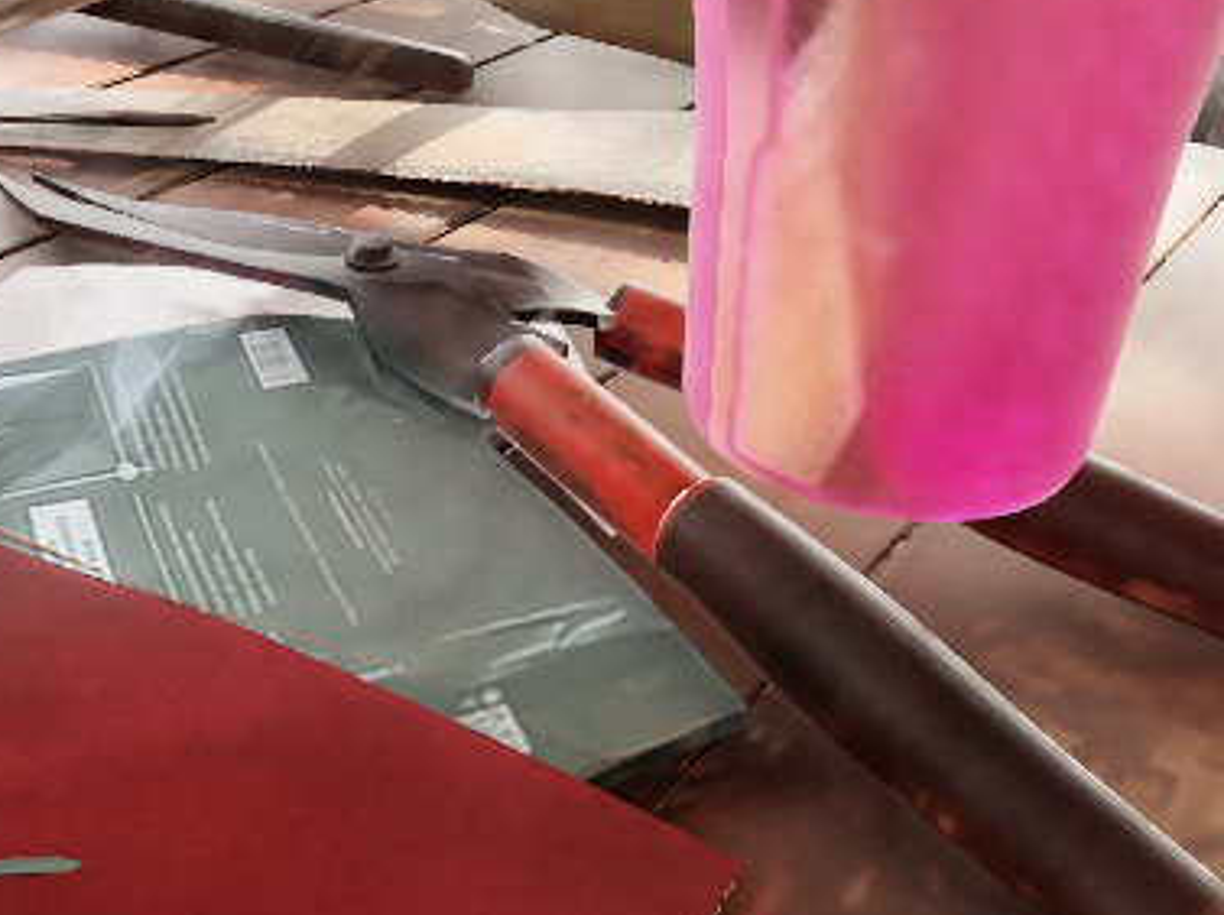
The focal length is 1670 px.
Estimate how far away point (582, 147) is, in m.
0.666
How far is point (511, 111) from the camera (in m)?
0.712
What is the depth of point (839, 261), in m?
0.284
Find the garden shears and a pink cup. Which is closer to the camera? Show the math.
Garden shears: pixel (784, 608), depth ≈ 36.4 cm
Pink cup: pixel (1008, 27), depth ≈ 25.4 cm
Depths: 25.4 < 36.4
Answer: pink cup
